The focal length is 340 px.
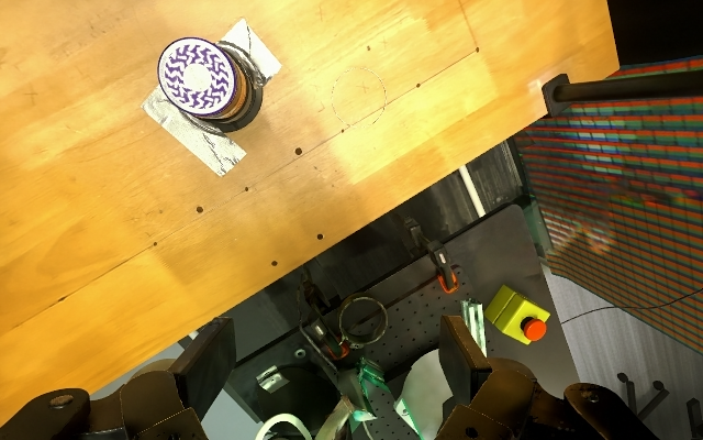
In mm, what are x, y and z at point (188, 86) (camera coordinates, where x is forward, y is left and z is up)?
(304, 148, 121)

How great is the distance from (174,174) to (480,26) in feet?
1.555

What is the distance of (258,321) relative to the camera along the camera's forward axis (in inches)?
58.50

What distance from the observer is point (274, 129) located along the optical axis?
1.502 feet

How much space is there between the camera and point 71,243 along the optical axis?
1.453 feet

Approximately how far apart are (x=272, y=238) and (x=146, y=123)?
0.219 m

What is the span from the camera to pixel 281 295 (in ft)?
4.835

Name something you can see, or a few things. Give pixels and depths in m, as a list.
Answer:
- tape roll (380, 330): 0.571 m

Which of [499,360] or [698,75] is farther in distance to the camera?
[698,75]

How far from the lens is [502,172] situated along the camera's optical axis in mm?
1543

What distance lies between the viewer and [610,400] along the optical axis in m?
0.085

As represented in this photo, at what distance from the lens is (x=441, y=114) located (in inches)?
19.87

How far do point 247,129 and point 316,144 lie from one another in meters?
0.095

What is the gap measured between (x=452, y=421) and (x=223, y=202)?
17.78 inches

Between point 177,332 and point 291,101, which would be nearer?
point 291,101

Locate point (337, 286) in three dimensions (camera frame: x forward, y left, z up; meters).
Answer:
(1.523, 0.062, -0.302)

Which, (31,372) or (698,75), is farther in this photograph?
(31,372)

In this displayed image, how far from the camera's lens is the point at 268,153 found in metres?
0.465
